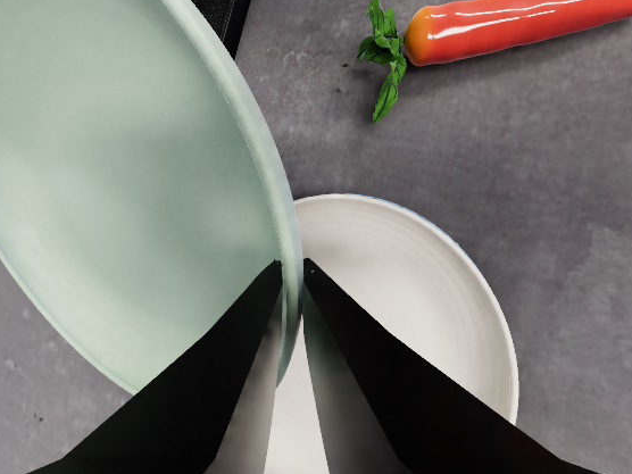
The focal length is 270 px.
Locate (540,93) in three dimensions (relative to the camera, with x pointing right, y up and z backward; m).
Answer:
(0.153, 0.103, -0.206)

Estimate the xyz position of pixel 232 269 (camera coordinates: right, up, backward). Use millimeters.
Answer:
(-37, -13, -110)

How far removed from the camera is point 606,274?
0.190 meters

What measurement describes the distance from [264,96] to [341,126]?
89mm

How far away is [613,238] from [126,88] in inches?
10.79

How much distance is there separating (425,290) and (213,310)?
5.45 inches

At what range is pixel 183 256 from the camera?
0.118m

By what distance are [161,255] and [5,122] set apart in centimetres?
10.7

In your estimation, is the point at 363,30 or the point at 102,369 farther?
the point at 363,30

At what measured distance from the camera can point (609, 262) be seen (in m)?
0.190

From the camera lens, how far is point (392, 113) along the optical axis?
22.8 centimetres

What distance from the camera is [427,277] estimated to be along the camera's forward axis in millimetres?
193

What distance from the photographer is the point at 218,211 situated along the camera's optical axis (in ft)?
0.325

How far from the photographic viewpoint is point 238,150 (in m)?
0.082

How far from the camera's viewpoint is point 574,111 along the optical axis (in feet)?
0.659

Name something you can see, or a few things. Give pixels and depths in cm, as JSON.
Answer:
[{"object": "carrot", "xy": [523, 25], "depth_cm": 18.7}]

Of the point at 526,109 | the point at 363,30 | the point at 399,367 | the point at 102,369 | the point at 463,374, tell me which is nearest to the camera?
the point at 399,367

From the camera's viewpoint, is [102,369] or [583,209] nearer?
[102,369]
